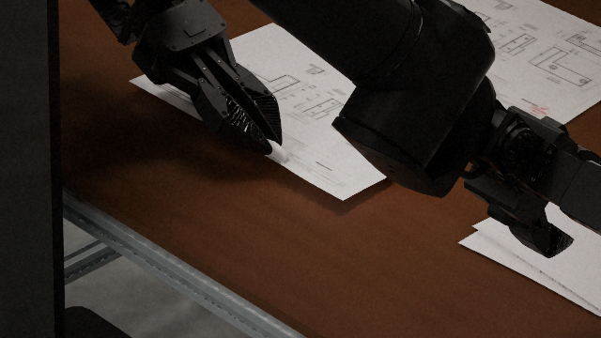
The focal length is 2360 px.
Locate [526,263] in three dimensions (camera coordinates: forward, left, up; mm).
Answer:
(2180, -209, -87)

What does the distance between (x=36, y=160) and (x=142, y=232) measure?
0.443ft

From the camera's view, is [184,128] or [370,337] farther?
[184,128]

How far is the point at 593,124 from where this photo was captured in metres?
2.39

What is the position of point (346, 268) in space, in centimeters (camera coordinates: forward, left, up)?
(216.8, -4.2, -9.1)

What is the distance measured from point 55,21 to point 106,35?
0.42 meters

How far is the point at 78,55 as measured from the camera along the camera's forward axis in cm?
247.2

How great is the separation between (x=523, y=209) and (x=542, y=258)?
0.898ft

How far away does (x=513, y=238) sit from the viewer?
2.21 meters

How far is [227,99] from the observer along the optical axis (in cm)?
229.1

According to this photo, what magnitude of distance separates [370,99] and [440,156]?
0.09 metres

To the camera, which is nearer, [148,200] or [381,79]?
[381,79]

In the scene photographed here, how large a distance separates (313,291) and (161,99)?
360 millimetres

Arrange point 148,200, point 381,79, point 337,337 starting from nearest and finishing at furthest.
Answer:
1. point 381,79
2. point 337,337
3. point 148,200

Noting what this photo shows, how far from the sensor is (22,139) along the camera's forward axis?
212.1cm

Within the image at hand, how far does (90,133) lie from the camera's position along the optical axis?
2.35 m

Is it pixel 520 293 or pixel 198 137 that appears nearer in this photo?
pixel 520 293

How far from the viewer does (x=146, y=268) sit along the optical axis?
87.48 inches

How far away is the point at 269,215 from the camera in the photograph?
223.5 cm

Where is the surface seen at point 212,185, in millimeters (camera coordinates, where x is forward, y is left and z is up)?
(2275, 85, -16)

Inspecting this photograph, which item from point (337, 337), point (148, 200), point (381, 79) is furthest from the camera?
point (148, 200)

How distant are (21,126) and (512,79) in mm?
586

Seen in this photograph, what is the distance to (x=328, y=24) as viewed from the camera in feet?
5.55
